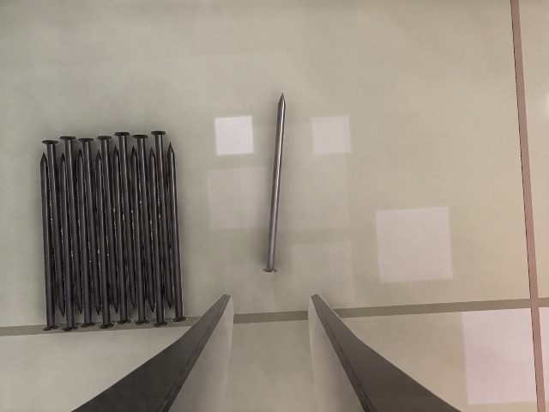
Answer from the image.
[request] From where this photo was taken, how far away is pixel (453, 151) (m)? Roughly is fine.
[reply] Roughly 0.15 metres.
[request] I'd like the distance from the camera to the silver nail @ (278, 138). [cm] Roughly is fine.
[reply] I'd say 15 centimetres.
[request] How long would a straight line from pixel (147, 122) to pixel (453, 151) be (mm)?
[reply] Roughly 130 millimetres in a straight line.
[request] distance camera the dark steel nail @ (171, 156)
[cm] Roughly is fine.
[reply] 15 centimetres, roughly.
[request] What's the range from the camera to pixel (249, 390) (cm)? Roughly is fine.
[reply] Close to 16 centimetres.
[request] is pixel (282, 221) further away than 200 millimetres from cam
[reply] No.
